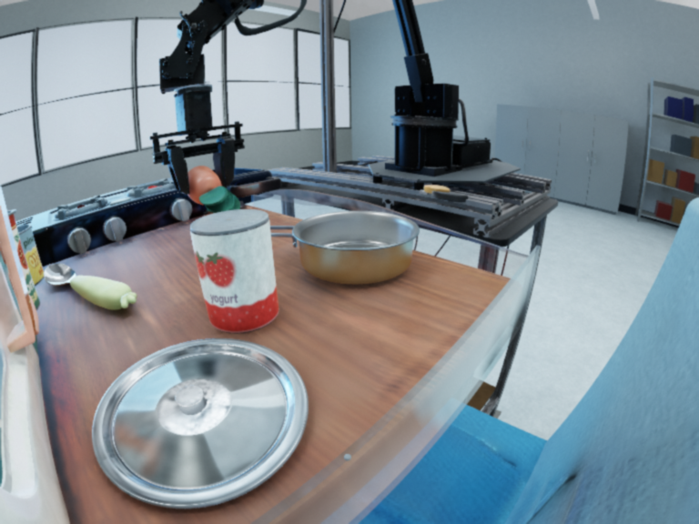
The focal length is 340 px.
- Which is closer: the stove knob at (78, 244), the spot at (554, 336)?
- the stove knob at (78, 244)
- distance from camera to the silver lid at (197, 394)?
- 121 millimetres
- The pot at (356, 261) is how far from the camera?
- 221 millimetres
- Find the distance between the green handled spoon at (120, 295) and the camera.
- 189 millimetres
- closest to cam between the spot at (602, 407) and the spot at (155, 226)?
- the spot at (602, 407)
